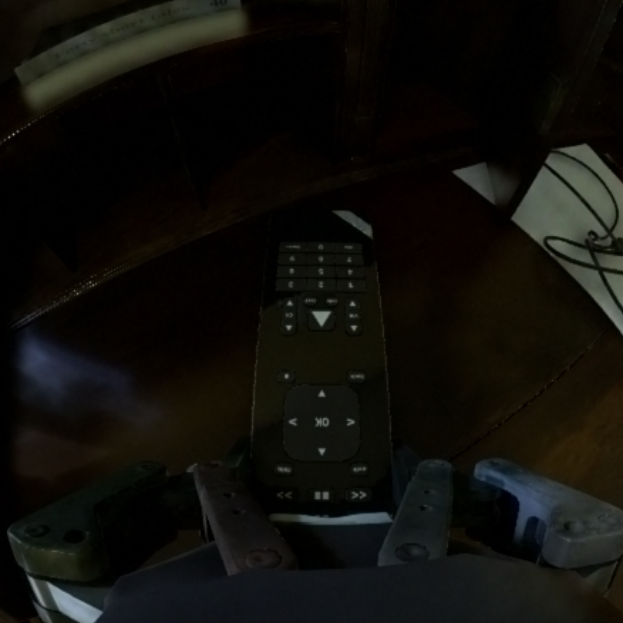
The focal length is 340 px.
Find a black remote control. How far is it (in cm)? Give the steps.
Position in the image: (336, 333)
Edge pixels: (256, 364), (386, 364)
Apparent size = 386 - 256 = 130 px
True size: about 5.5 cm
Distance = focal length * true size / apparent size = 340 * 5.5 / 130 = 14.4 cm
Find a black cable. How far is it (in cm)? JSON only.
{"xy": [592, 233], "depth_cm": 22.4}
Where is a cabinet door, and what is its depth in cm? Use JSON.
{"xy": [525, 127], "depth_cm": 19.4}
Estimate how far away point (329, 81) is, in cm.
20.5
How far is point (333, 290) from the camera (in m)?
0.158
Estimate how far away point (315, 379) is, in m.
0.140
